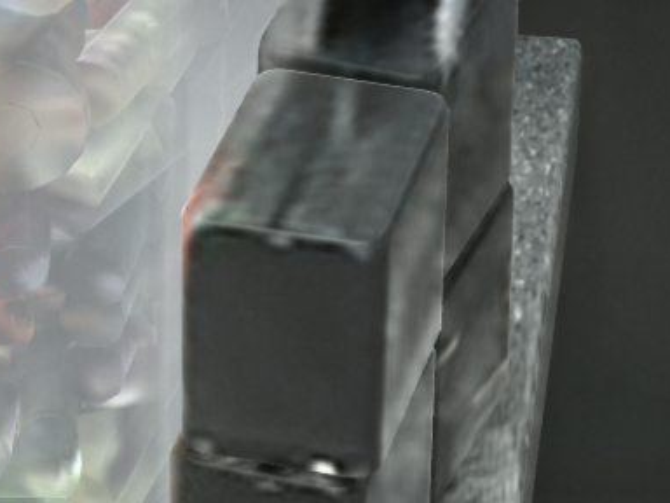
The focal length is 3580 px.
The depth at the spot at (x=649, y=416) is 41.9 inches.
The depth of the spot at (x=205, y=484) is 29.1 inches.
As far as I can tell, the spot at (x=292, y=77) is 29.4 inches from the camera.
Between the spot at (x=273, y=107) and the spot at (x=540, y=154), the one that comes first in depth is the spot at (x=273, y=107).
The depth at the spot at (x=456, y=461) is 32.5 inches.
The camera sees the spot at (x=449, y=37) at a depth of 30.0 inches.
The segment joining the spot at (x=205, y=484) and the spot at (x=292, y=77) has a length of 3.4 inches.
As the crow flies, the spot at (x=273, y=107) to the spot at (x=449, y=37) is 1.8 inches.
